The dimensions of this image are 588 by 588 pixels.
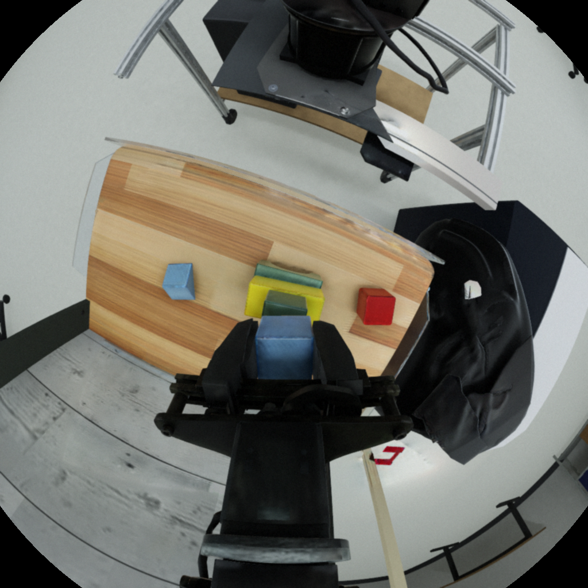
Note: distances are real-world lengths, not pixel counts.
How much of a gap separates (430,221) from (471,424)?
1.480 ft

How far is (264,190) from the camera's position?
0.223 meters

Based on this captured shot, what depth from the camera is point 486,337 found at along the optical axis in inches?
10.52

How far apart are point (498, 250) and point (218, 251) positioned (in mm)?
360

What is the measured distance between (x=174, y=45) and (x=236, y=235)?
39.5 cm

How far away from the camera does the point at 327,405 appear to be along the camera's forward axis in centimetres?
9.4

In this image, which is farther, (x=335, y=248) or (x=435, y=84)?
(x=335, y=248)

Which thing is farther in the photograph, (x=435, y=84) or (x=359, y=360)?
(x=359, y=360)

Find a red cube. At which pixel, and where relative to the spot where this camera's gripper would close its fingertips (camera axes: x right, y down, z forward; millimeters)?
(370,310), offset (75, -9, 84)

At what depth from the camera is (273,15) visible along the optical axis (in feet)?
0.493

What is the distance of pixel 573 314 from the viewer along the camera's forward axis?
0.302 m

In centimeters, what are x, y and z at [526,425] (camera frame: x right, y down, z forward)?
(61.5, 34.6, 38.6)

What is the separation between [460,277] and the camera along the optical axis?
1.133 feet

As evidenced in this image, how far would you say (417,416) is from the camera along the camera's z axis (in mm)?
313

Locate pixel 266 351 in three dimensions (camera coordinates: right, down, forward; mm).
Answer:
(-14, 29, 121)

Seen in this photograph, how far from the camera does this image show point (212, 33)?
0.786 feet

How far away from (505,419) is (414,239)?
1.593 ft

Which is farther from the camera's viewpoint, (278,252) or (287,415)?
(278,252)
